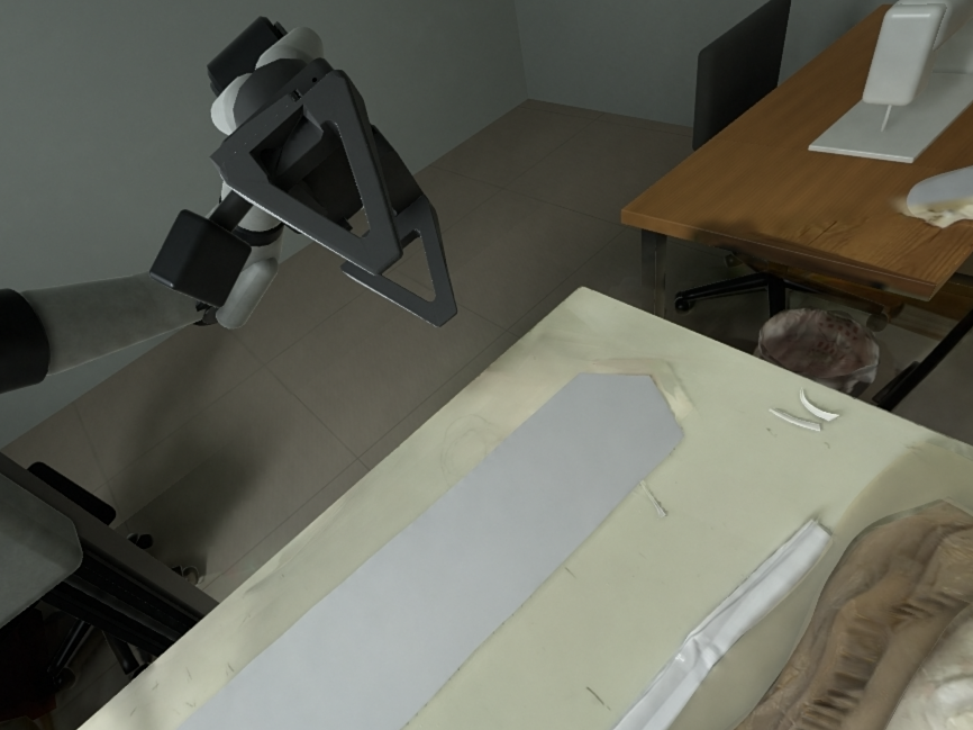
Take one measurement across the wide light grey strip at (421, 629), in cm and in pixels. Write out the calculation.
Real span ≈ 14.8 cm
Endpoints: (363, 563), (457, 669)
Apparent span = sqrt((457 - 363)^2 + (669 - 563)^2) = 142 px
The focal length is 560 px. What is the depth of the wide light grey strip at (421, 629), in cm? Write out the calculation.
Depth = focal length * real span / apparent span = 560 * 14.8 / 142 = 58.4 cm
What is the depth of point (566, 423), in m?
0.660
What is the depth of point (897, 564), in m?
0.439
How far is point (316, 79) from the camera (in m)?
0.248
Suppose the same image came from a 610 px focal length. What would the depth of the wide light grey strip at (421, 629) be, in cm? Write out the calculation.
Depth = focal length * real span / apparent span = 610 * 14.8 / 142 = 63.6 cm
